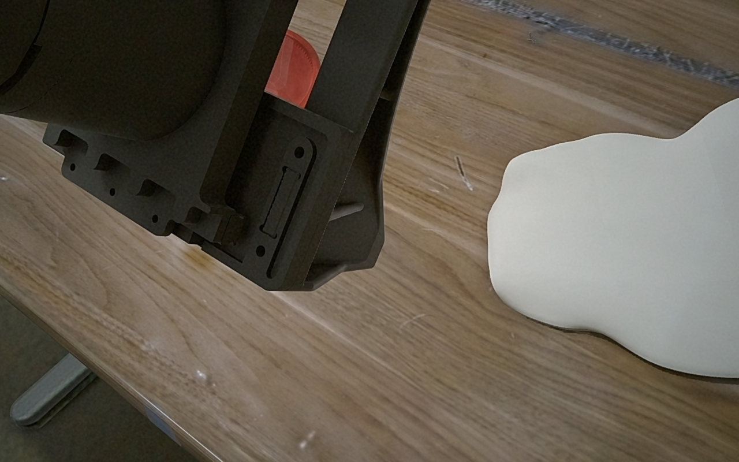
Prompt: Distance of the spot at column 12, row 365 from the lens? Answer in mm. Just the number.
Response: 1681

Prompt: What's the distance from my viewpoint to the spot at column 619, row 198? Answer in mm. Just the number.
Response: 575

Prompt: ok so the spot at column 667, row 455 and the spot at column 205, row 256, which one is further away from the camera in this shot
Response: spot at column 205, row 256

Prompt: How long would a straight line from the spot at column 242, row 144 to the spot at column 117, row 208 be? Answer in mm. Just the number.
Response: 47

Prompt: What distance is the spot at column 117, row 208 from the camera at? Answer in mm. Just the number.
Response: 263

